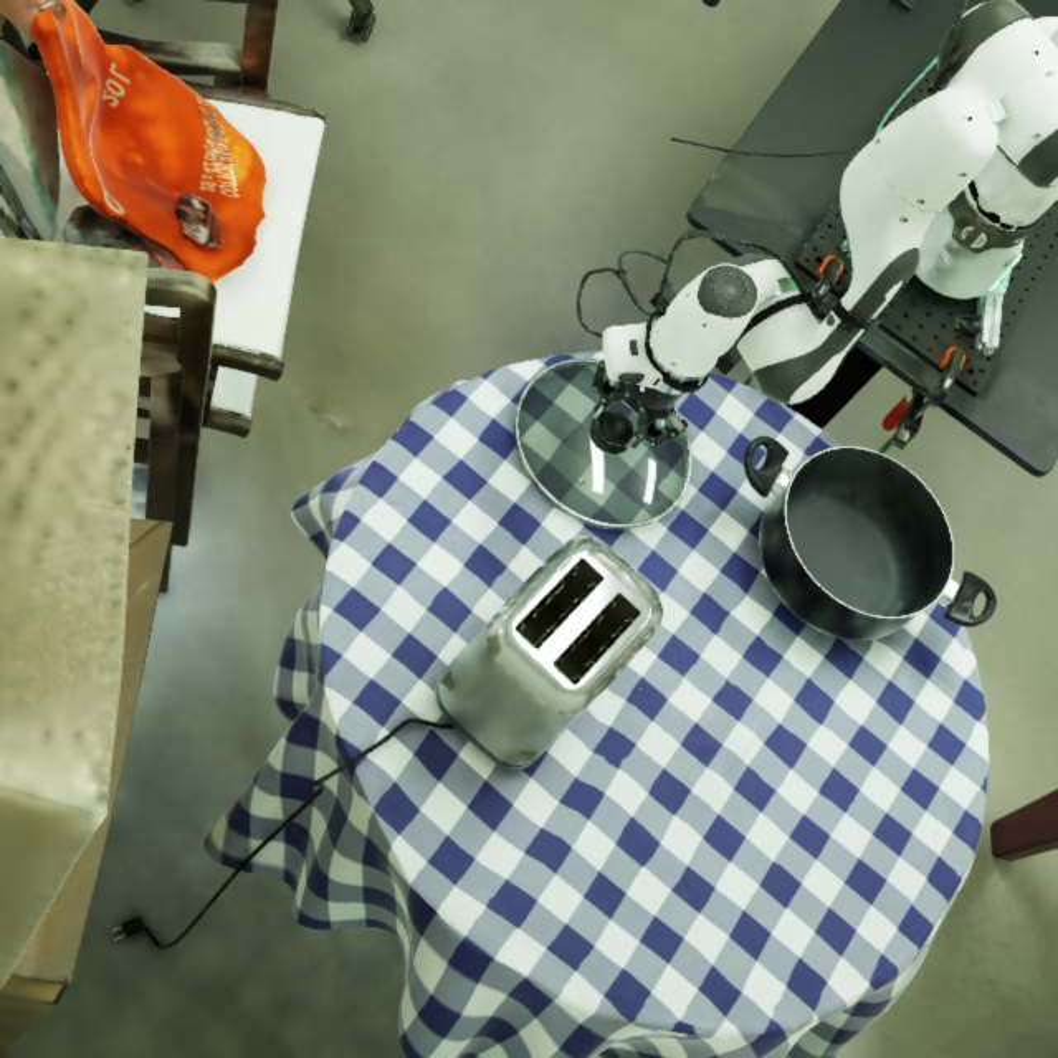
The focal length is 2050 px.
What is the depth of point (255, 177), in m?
2.811
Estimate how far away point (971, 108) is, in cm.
218.1
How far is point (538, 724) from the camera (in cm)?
230.2
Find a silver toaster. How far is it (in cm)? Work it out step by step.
Location: (516, 660)
Opposite edges: (466, 738), (632, 565)
Size in the image = √((632 − 466)² + (738 − 565)²) = 240 px
True size ≈ 27.9 cm
Depth = focal length × true size / size in the image = 2050 × 27.9 / 240 = 238.3 cm
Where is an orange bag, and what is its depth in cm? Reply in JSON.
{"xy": [204, 185], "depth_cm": 279.9}
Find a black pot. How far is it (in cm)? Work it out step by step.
Location: (855, 508)
Opposite edges: (859, 448), (883, 636)
Size in the image = √((883 − 859)² + (636 − 448)²) = 190 px
True size ≈ 25.3 cm
Depth = focal length × true size / size in the image = 2050 × 25.3 / 190 = 273.0 cm
